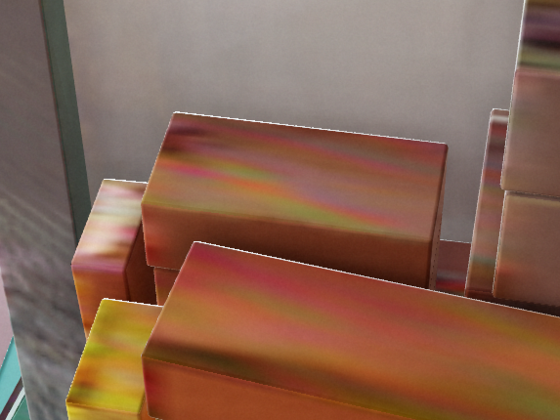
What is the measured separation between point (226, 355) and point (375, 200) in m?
0.042

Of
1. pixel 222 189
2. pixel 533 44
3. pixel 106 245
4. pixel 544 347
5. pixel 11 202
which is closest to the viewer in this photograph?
pixel 533 44

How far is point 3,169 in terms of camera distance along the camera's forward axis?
32.2 cm

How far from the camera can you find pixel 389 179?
0.271 meters

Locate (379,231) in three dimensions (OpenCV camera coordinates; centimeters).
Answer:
(1.7, 0.4, 26.2)

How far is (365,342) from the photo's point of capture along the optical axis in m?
0.246

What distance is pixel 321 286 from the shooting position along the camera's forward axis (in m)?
0.255

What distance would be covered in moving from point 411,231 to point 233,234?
0.032m

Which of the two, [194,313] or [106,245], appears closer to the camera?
[194,313]

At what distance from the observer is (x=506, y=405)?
0.777 ft

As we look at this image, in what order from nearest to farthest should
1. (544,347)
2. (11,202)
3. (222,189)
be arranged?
1. (544,347)
2. (222,189)
3. (11,202)

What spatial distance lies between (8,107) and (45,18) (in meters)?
0.026

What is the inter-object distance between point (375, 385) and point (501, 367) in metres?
0.020

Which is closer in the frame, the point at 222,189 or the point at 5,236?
the point at 222,189

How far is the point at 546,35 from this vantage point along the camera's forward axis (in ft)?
0.738

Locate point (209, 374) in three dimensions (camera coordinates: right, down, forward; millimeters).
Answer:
(-11, 26, 242)

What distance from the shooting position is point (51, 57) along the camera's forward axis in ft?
0.978

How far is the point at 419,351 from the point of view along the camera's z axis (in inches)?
9.63

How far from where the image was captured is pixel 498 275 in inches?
9.81

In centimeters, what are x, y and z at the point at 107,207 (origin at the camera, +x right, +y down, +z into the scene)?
(-3.4, 0.0, 29.8)

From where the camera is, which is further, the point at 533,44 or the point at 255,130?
the point at 255,130

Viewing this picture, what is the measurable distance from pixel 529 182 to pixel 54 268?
14.0cm

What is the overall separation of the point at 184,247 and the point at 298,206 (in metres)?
0.023
